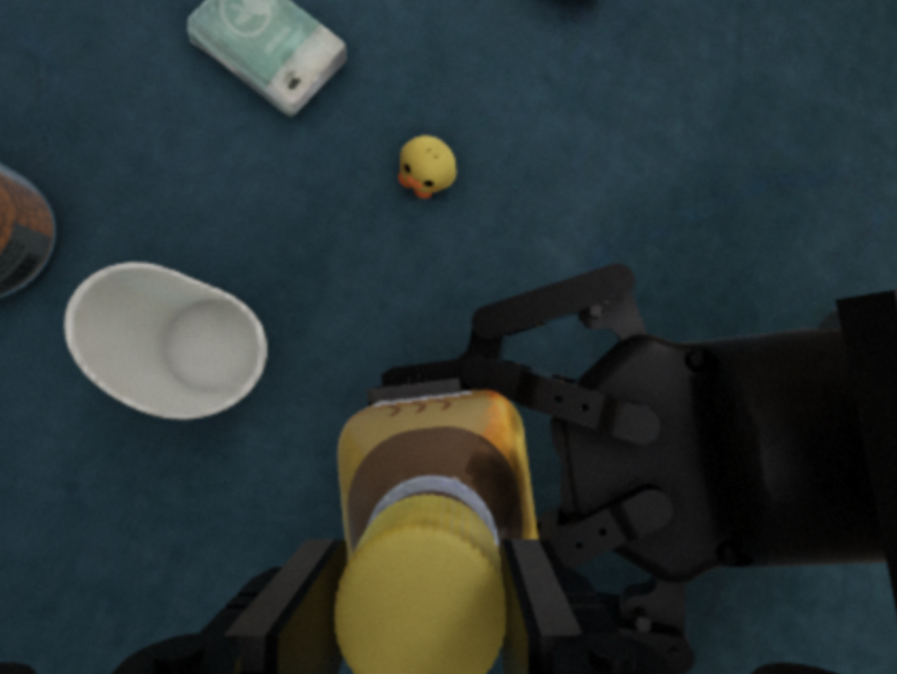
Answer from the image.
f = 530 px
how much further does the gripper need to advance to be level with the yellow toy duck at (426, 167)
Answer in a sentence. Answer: I'd say 199 millimetres.
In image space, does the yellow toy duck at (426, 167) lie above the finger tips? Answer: Yes.
